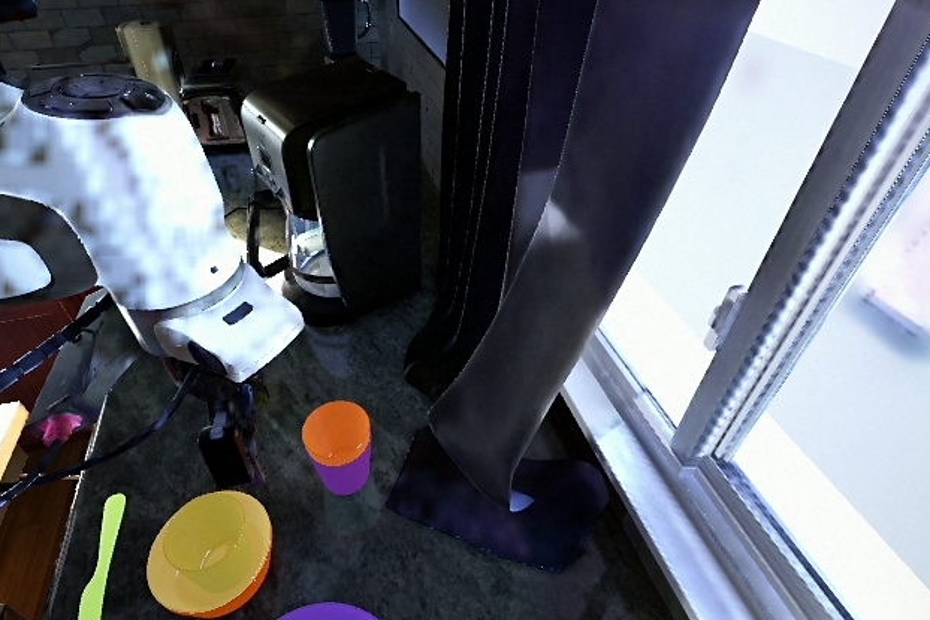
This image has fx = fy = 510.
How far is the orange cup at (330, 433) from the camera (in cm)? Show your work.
True size ≈ 7.8 cm
Edges: (302, 433), (368, 433)
Size in pixels = 368 - 302 = 66 px
Depth = focal length * true size / size in pixels = 510 * 7.8 / 66 = 60.3 cm
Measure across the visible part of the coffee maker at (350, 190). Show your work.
True size ≈ 39.3 cm
Edges: (320, 67), (379, 308)
Size in pixels = sqrt((379 - 320)^2 + (308 - 67)^2) = 248 px
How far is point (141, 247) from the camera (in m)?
0.30
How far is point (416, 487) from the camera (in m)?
0.63
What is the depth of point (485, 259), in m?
0.64
